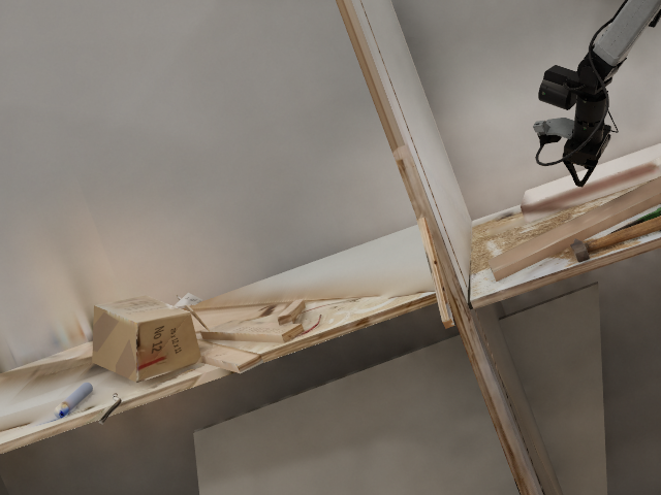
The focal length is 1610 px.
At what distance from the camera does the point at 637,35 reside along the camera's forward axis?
2.947 m

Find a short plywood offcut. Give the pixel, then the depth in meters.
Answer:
[284,318], 3.069 meters

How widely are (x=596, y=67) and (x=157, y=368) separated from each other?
1001mm

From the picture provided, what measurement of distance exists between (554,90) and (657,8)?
0.266m

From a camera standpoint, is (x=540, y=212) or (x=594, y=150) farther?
(x=540, y=212)

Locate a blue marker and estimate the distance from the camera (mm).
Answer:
(83, 393), 3197 mm

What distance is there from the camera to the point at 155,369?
3.078 meters

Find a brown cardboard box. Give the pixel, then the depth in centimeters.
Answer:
[153, 339], 306.8 centimeters

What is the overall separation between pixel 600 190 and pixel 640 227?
0.392 meters

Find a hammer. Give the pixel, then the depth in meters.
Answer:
[579,253], 2.917 meters

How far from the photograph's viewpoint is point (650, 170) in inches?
129.57

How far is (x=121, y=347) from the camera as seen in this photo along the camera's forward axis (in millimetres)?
3134

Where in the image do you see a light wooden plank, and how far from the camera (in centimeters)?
(608, 217), 307.0 centimeters

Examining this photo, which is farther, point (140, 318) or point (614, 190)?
point (614, 190)

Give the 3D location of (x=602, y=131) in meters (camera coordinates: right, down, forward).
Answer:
(0.521, -0.223, 3.093)

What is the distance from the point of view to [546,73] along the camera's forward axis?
3.072 metres

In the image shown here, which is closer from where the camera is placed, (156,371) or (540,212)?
(156,371)

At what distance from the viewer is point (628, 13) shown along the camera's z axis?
9.601 ft

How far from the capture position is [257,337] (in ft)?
10.179

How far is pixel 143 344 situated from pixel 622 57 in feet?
3.429

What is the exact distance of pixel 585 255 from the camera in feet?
9.570

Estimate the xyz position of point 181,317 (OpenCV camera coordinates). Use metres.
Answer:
(-0.285, 0.133, 3.083)
